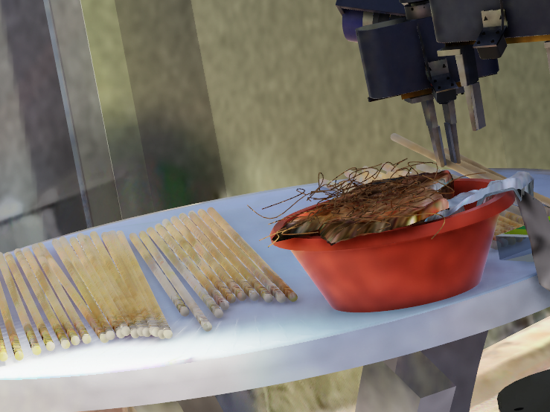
What distance separates the tan stick at (158,226) from the camera? Answer: Around 15.1 ft.
Say the depth of pixel (371,256). Answer: Around 12.8 ft.
Please tell me whether pixel (324,265) or pixel (527,390) is farther from the camera. Answer: Pixel (527,390).
What's the spatial distance between the tan stick at (158,226) and pixel (483,260)? Answer: Around 2.4 ft.
